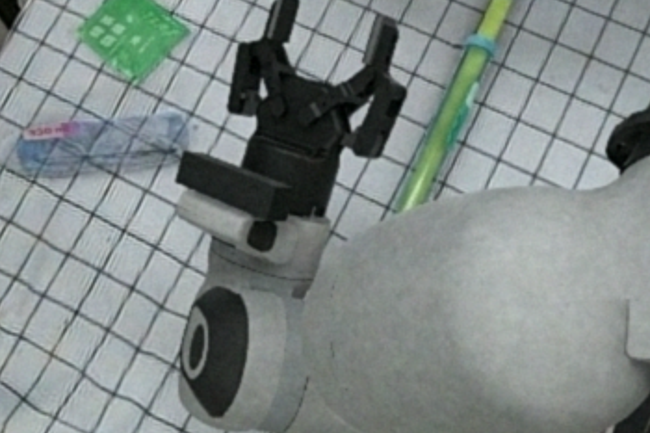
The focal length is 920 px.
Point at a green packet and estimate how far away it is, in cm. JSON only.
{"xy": [136, 43], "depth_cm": 101.0}
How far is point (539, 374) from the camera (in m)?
0.305
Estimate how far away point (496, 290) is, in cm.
31.0
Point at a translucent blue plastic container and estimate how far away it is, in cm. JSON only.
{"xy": [88, 138], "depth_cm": 97.0}
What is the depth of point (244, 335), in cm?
60.8
